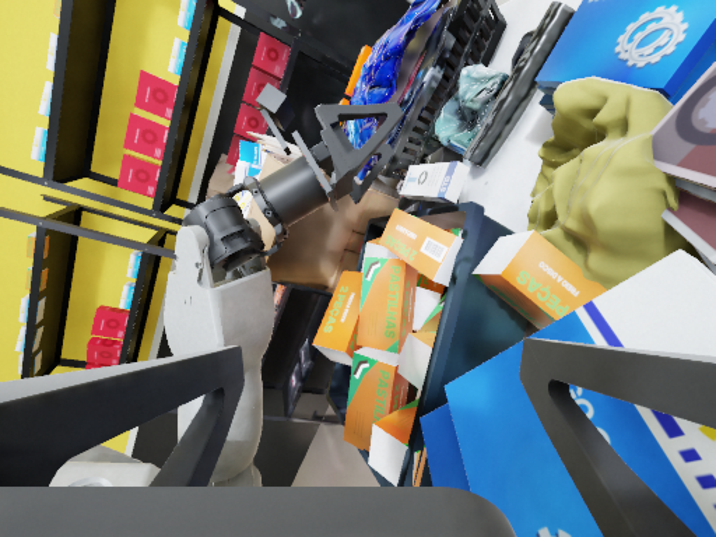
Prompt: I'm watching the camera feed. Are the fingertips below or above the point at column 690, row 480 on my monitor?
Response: Above

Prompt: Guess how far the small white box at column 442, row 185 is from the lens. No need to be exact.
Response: 43 centimetres

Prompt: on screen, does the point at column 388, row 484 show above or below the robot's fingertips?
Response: Below

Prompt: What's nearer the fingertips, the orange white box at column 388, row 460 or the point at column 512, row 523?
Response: The point at column 512, row 523

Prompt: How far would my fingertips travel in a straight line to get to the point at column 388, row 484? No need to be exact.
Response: 26 centimetres

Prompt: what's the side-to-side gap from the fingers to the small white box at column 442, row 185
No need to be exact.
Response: 11 centimetres to the right

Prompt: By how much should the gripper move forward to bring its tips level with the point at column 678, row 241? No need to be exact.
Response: 11 centimetres

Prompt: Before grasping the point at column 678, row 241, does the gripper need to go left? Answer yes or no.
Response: No

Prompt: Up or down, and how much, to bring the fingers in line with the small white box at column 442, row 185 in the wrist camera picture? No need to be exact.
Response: 6 centimetres up

